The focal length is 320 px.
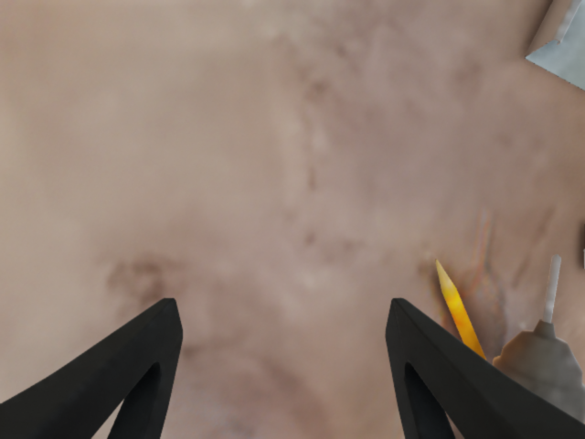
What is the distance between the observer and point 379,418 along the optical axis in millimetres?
177

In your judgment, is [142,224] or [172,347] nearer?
[172,347]

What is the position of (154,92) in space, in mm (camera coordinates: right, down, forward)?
(-72, -66, 168)

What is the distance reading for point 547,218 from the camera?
6.97 inches

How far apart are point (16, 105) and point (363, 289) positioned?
0.20 m

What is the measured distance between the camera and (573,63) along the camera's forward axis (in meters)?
0.17

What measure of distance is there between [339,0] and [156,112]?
113mm

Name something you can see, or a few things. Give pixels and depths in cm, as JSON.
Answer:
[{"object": "yellow pencil", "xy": [452, 302], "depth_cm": 16.9}]

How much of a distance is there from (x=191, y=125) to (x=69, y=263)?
0.317ft

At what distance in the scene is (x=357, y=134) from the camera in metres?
0.17

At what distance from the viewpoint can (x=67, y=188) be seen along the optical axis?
6.62 inches

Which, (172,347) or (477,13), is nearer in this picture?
(172,347)

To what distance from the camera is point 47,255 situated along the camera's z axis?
6.64 inches

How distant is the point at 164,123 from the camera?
0.555 feet

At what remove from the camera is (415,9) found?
6.77 inches

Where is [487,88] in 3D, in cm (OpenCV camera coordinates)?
(10.6, -7.1, 17.4)

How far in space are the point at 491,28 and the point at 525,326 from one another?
0.16 meters
